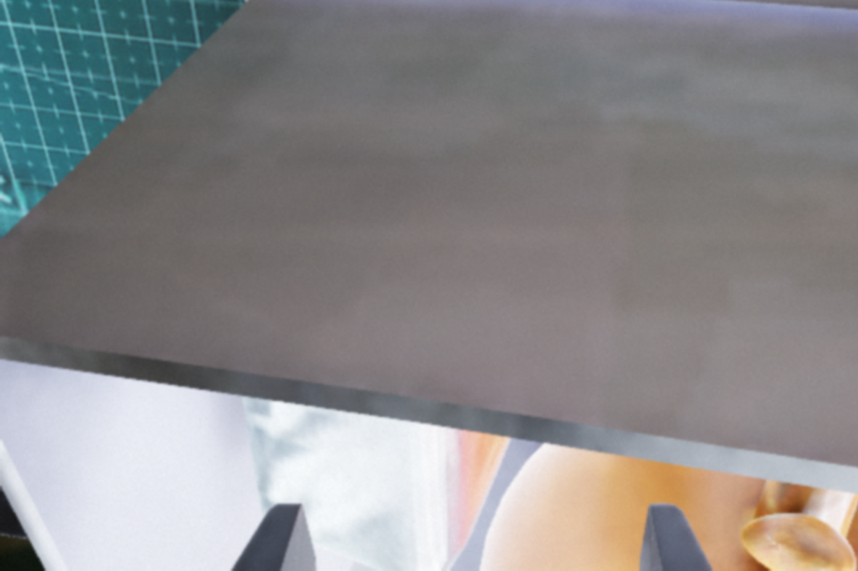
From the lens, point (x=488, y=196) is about 10.7 centimetres away.
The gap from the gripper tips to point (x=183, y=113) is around 5.9 centimetres.
